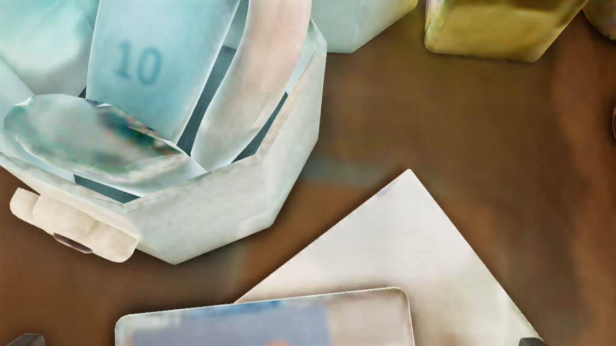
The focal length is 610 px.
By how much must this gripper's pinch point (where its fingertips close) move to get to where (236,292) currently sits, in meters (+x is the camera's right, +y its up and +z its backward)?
(-0.011, 0.008, -0.021)

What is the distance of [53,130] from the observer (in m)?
0.094

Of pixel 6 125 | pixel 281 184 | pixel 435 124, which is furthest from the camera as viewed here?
pixel 435 124

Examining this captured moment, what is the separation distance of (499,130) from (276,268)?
0.202 feet

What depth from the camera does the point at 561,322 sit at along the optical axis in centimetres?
13.0

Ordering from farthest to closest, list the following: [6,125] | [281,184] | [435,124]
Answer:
[435,124]
[281,184]
[6,125]

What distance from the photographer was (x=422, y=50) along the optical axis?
149 mm

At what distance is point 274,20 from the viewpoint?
0.094 m

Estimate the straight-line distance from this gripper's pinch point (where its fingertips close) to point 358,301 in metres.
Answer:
0.018

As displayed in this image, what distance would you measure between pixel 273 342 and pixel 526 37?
0.088 meters

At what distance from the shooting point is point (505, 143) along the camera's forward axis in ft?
0.466

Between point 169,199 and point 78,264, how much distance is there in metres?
0.050

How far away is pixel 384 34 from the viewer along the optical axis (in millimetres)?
150

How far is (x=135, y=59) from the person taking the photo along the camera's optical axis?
10.9 cm

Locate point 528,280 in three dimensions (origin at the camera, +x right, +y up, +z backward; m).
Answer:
(0.048, -0.024, -0.132)

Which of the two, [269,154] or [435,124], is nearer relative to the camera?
[269,154]

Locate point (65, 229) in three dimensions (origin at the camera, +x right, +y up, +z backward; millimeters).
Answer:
(-38, -9, -95)

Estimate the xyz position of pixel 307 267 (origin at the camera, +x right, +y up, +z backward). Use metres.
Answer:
(0.000, -0.020, -0.127)

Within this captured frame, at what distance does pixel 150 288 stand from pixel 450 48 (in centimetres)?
8.8

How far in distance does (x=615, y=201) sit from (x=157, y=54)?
0.105 metres

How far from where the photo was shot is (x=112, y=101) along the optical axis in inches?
4.58

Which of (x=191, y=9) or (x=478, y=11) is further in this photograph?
(x=478, y=11)

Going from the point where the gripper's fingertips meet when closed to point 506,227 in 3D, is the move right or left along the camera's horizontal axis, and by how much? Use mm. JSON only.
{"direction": "right", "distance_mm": 49}

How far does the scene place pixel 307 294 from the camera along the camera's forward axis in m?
0.126

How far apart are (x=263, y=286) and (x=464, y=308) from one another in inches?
1.65

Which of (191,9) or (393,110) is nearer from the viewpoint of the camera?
(191,9)
